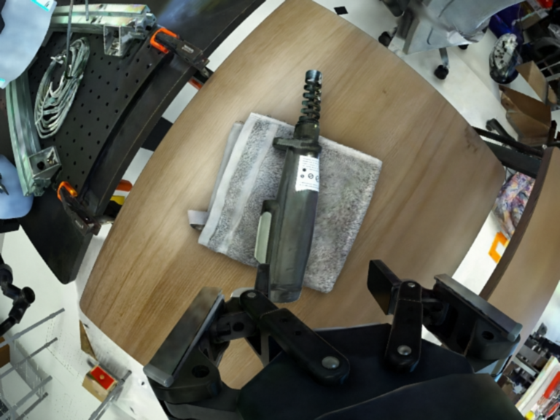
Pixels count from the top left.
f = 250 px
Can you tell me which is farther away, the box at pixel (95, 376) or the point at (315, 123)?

box at pixel (95, 376)

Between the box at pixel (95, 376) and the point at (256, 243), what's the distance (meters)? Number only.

1.411

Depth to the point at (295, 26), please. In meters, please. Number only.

0.290

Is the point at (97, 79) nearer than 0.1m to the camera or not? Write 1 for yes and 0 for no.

0

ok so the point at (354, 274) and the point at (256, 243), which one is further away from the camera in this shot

point at (354, 274)

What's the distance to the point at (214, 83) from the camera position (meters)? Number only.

0.297

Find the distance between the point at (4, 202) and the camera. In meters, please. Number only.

0.227

